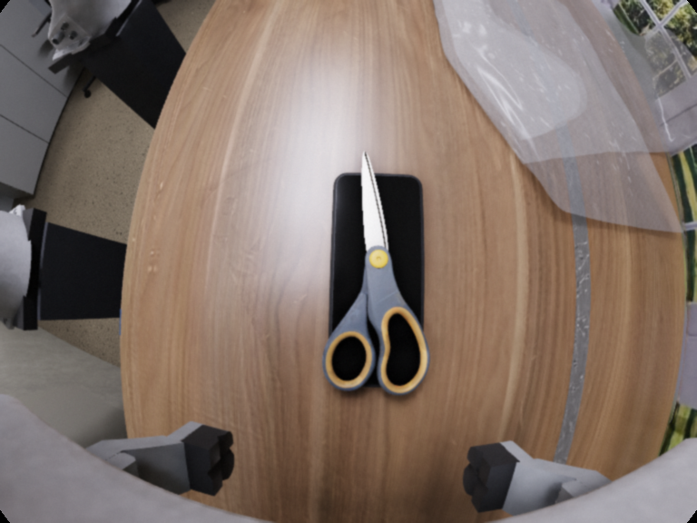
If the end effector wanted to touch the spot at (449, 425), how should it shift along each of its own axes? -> The fingertips will meet the spot at (449, 425) after a gripper-frame move of 8.4cm to the right, 6.1cm down and 15.4cm forward.
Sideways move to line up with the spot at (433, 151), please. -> With respect to the gripper tips, the lateral displacement of the spot at (433, 151) is 7.4cm to the right.
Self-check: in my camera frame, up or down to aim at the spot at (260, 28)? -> Pointing the TCP at the spot at (260, 28) means moving it in the image up.
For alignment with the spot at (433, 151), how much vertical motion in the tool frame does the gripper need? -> In end-effector coordinates, the vertical delta from the gripper's pointing axis to the spot at (433, 151) is 18.7cm up.
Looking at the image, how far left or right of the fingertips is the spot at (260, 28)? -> To be in line with the spot at (260, 28), the fingertips should slide 11.7cm to the left.
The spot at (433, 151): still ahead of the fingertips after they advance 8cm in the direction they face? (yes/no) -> yes
